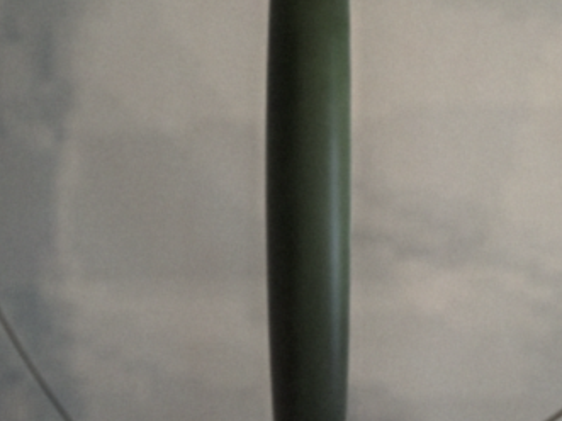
The depth of pixel [243, 140] is 0.139 m.
In camera coordinates, the broom at [321, 360] has a depth of 0.074 m.
The actual distance between the broom at [321, 360] and pixel [503, 160] is close to 0.104 m.
The camera sees pixel [80, 174] at a depth of 0.148 m.
The estimated depth of pixel [503, 160] from the camera is 0.129 m.
Measured from the camera, the closer of pixel [530, 340] and pixel [4, 204] is pixel [530, 340].
